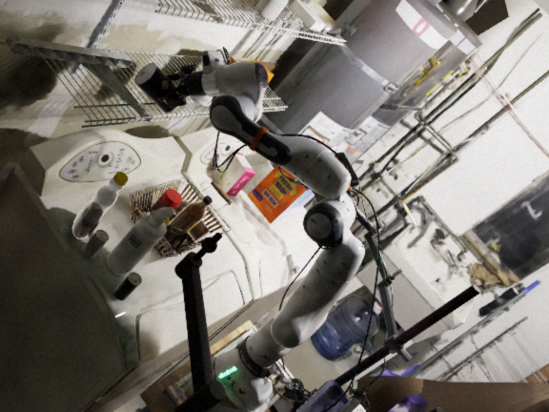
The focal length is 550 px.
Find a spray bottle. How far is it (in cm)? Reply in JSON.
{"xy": [134, 238], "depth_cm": 153.2}
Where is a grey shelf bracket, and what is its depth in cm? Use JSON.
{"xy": [41, 51], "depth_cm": 154.5}
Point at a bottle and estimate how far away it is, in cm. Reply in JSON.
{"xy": [194, 215], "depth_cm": 180.7}
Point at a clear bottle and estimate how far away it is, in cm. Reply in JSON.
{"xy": [96, 209], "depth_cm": 154.6}
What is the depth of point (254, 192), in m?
2.353
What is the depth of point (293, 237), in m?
2.387
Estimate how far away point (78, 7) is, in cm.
158.6
